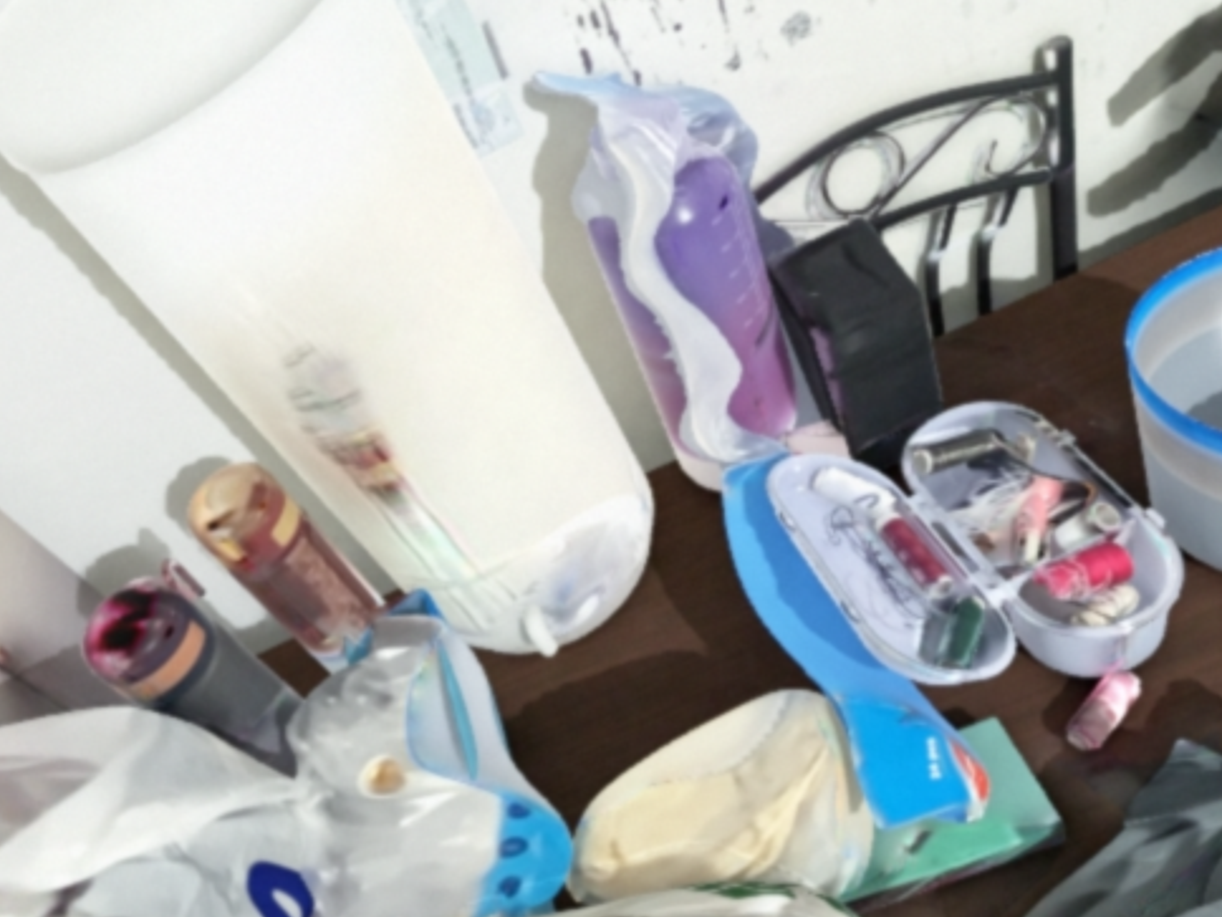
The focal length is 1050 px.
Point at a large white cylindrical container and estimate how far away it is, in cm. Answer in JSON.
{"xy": [319, 223], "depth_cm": 53.4}
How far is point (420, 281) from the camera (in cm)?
58.1
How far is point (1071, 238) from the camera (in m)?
0.868
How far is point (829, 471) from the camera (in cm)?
71.7
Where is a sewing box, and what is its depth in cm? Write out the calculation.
Pixel: (907, 642)
Edges: (833, 600), (1140, 508)
Size in pixels = √((1140 - 833)² + (600 - 508)²) = 320 px
Actual size ≈ 19.8 cm
Depth = focal length · actual size / size in pixels = 1050 · 19.8 / 320 = 65.0 cm
